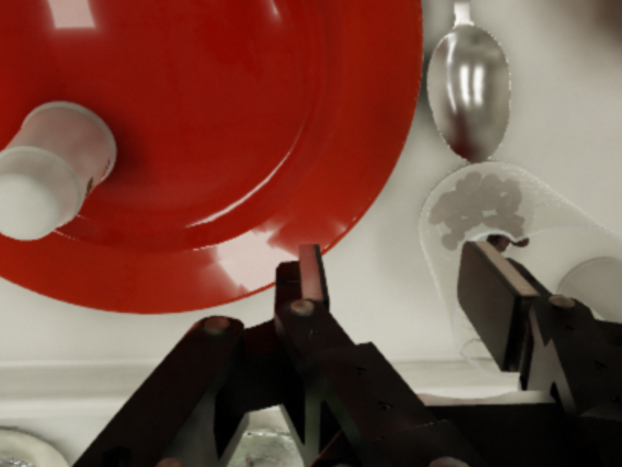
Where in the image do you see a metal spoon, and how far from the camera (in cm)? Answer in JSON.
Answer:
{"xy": [482, 118], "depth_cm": 26.9}

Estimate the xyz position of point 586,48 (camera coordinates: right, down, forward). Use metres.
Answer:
(0.133, -0.090, 0.269)

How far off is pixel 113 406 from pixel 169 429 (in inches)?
10.52

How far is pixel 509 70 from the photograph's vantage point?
271mm

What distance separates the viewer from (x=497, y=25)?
25.9 centimetres

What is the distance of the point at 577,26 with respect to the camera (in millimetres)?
263

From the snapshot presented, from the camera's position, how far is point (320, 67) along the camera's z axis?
0.842 feet

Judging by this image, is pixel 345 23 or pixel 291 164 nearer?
pixel 345 23

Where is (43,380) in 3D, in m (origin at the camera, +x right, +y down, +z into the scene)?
(-0.166, 0.091, 0.330)

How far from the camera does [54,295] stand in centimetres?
28.3

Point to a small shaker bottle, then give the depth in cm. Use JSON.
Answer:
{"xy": [58, 142], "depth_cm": 22.4}

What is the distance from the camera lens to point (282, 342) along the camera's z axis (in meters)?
0.12

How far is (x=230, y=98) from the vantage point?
0.853 feet

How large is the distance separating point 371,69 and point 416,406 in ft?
0.62

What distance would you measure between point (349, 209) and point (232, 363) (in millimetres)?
175

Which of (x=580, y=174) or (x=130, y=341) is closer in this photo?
(x=580, y=174)

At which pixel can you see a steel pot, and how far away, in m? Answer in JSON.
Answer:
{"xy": [35, 450], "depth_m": 0.365}

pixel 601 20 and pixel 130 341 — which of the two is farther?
pixel 130 341

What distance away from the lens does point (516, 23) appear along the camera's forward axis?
0.851 feet

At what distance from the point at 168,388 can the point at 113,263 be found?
0.21 metres
